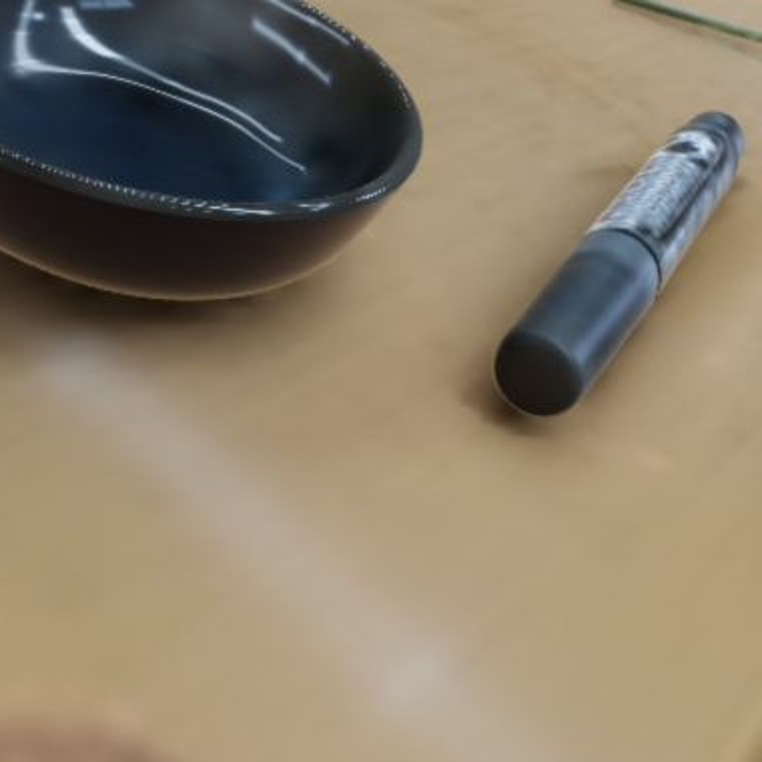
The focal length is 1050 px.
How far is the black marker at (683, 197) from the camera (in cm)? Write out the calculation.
Physical size ≈ 1.9 cm
Edge pixels: (639, 169), (709, 215)
Size in pixels = √((709 - 639)² + (215 - 169)²) = 84 px
Depth = focal length × physical size / size in pixels = 1050 × 1.9 / 84 = 23.8 cm
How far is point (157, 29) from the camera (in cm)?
20.3
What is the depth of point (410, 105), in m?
0.186
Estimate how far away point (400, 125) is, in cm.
18.5
